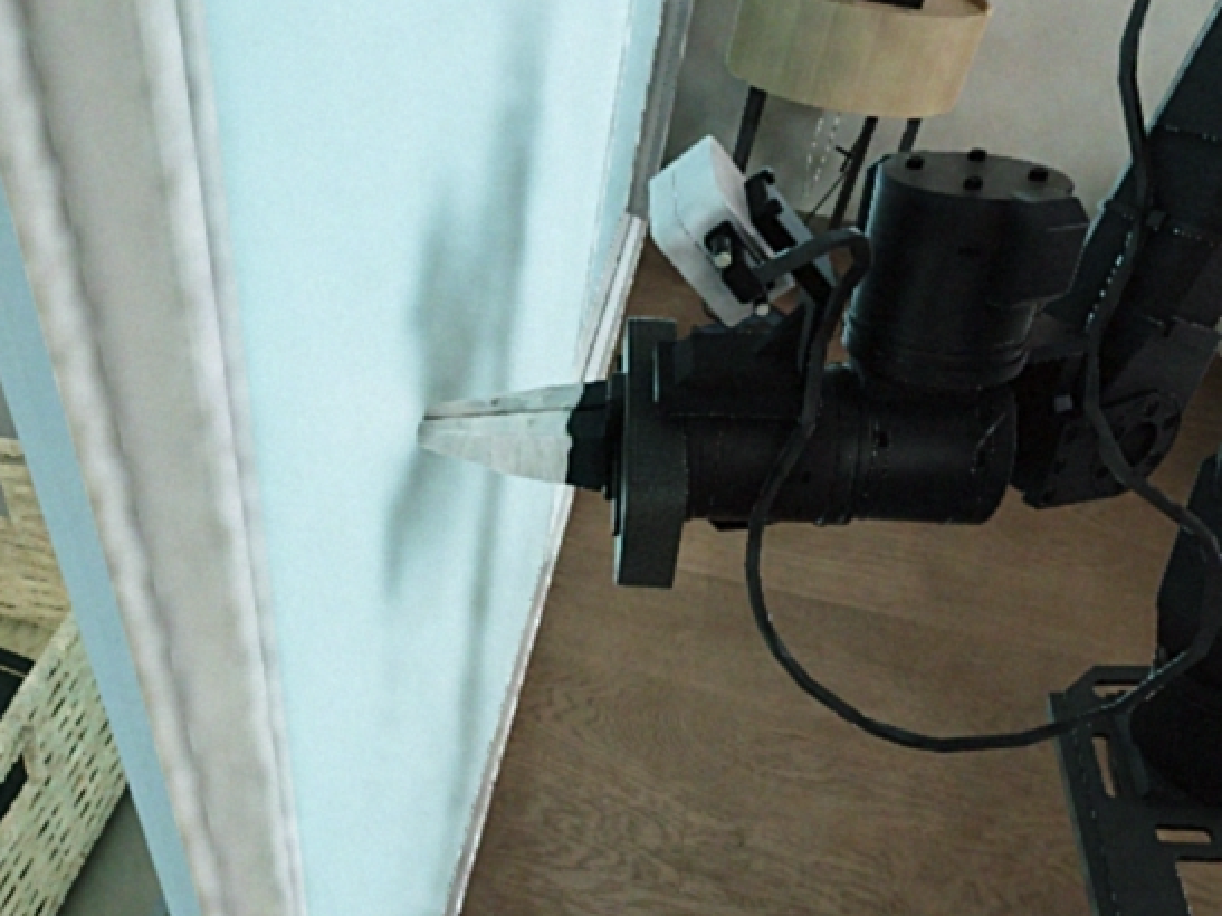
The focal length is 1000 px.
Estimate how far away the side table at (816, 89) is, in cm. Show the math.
True size ≈ 35.3 cm
Edges: (730, 69), (930, 116)
Apparent size = √((930 - 730)² + (116 - 69)²) = 205 px
Depth = focal length × true size / apparent size = 1000 × 35.3 / 205 = 172.2 cm
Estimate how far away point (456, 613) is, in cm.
58.6
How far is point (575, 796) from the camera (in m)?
1.13
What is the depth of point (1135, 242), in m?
0.35
